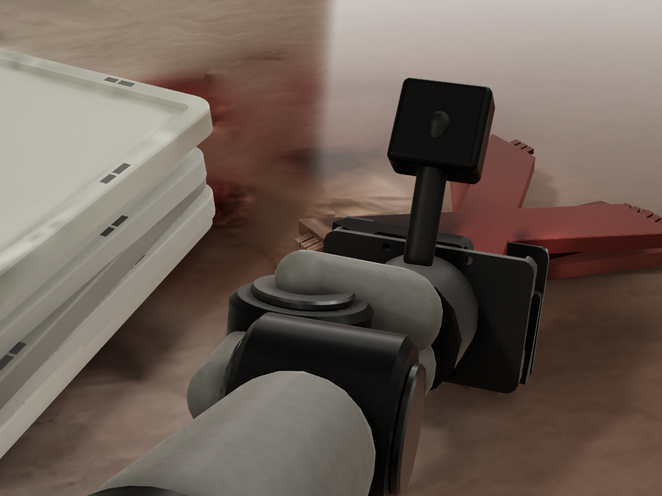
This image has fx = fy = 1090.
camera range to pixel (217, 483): 23.8cm
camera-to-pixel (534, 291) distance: 52.8cm
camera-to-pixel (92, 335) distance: 61.8cm
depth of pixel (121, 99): 68.5cm
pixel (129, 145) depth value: 63.8cm
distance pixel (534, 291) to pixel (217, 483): 31.7cm
